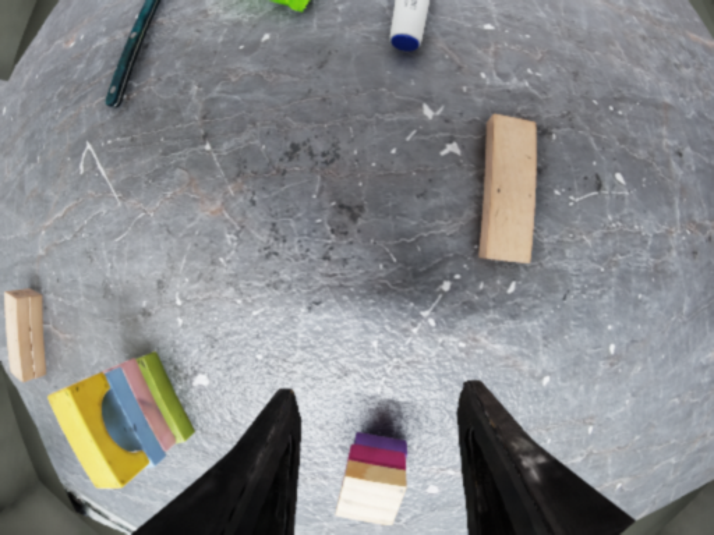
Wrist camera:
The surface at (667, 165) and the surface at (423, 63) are 7.1 inches apart.
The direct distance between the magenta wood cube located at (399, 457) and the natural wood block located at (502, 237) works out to 4.9 inches.
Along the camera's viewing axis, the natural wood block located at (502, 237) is 6.1 inches out.
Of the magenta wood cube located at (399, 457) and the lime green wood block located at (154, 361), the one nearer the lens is the magenta wood cube.
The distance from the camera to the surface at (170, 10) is 7.0 inches.
